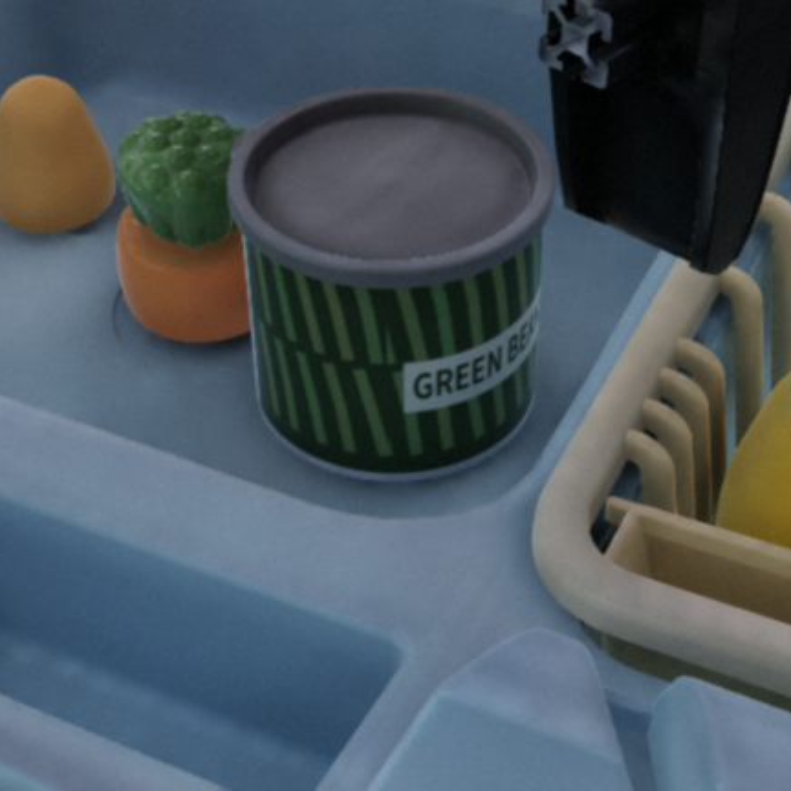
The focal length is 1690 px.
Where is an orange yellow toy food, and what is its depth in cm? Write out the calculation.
Pixel: (41, 118)
Edges: (51, 76), (51, 232)
Span in pixels = 232 − 76 = 156 px
Real span ≈ 3.9 cm
Depth = focal length × real span ÷ span in pixels = 1690 × 3.9 ÷ 156 = 42.2 cm
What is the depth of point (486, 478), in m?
0.352
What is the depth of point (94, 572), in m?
0.280
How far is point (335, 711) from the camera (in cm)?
27.0
